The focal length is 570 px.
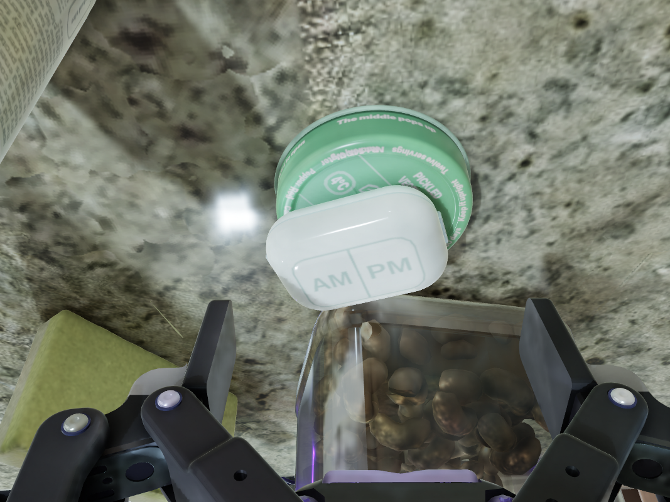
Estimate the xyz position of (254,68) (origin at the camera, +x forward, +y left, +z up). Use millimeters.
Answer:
(178, 25, 57)

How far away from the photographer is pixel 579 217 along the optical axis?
0.748 feet

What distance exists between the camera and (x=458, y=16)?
0.165 meters

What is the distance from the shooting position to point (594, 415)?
120 mm

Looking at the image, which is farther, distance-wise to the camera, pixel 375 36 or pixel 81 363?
pixel 81 363

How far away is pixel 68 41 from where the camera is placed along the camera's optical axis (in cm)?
13.6

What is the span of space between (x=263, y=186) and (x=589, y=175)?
0.122 metres

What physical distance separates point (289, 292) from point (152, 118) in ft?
0.249

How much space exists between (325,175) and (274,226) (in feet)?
0.080

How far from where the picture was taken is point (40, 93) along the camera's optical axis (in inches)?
4.92

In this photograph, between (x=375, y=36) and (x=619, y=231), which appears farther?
(x=619, y=231)

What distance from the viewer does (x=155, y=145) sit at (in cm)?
19.9

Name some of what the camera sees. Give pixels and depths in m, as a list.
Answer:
- white pill box [309, 249]: 0.185 m

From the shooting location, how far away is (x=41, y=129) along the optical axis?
0.637ft

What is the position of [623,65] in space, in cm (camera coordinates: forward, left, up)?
(17.8, -9.1, 5.8)

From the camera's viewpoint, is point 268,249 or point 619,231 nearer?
point 268,249

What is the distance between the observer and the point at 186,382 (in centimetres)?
13.4

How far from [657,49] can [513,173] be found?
0.059 m
